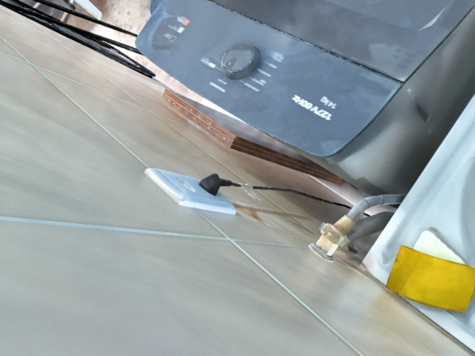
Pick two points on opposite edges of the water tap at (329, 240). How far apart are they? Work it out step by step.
True size ≈ 7.5 cm
Edges: (318, 255), (347, 216)
Size in pixels = sqrt((347 - 318)^2 + (255 - 216)^2) = 49 px
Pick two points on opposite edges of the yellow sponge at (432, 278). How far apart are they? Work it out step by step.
True size ≈ 7.5 cm
Edges: (425, 305), (439, 258)
Size in pixels = sqrt((439 - 425)^2 + (305 - 258)^2) = 49 px
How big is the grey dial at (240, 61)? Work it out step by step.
True size ≈ 7.5 cm
Edges: (222, 61), (260, 61)
Size in pixels = 260 - 222 = 38 px
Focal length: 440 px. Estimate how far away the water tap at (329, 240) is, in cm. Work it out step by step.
Depth = focal length * true size / size in pixels = 440 * 7.5 / 49 = 67.3 cm
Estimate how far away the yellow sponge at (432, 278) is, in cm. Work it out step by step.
Depth = focal length * true size / size in pixels = 440 * 7.5 / 49 = 67.3 cm
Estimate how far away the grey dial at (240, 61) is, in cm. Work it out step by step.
Depth = focal length * true size / size in pixels = 440 * 7.5 / 38 = 86.8 cm
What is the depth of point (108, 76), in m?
1.288
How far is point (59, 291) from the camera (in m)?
0.262
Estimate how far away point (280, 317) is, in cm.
39.6
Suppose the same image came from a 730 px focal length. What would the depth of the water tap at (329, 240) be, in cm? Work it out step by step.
Depth = focal length * true size / size in pixels = 730 * 7.5 / 49 = 111.7 cm
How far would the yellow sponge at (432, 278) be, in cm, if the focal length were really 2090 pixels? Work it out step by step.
Depth = focal length * true size / size in pixels = 2090 * 7.5 / 49 = 319.9 cm
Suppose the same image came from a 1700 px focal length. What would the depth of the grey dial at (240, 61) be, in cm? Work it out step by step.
Depth = focal length * true size / size in pixels = 1700 * 7.5 / 38 = 335.5 cm
